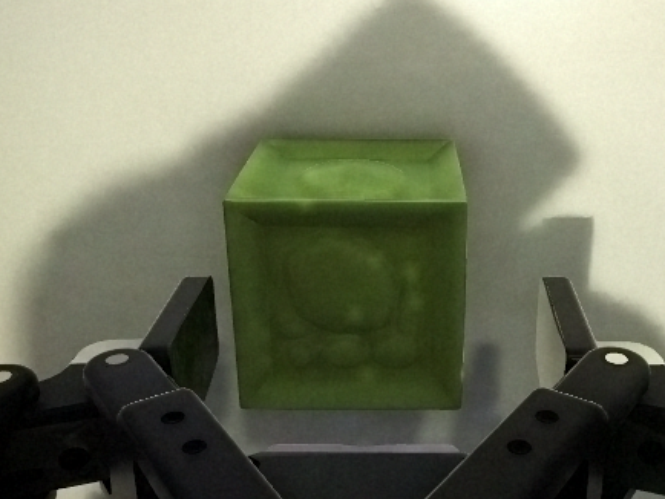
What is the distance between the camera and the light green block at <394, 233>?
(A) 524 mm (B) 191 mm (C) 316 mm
(B) 191 mm
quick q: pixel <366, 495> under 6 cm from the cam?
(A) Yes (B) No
(B) No
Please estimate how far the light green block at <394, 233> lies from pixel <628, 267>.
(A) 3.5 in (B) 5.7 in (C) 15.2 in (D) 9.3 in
(A) 3.5 in
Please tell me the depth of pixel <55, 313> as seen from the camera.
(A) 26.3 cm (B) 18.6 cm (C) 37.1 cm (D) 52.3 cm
(A) 26.3 cm
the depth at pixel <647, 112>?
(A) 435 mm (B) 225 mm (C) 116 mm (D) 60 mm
(B) 225 mm
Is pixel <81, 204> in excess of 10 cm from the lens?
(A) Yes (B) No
(A) Yes
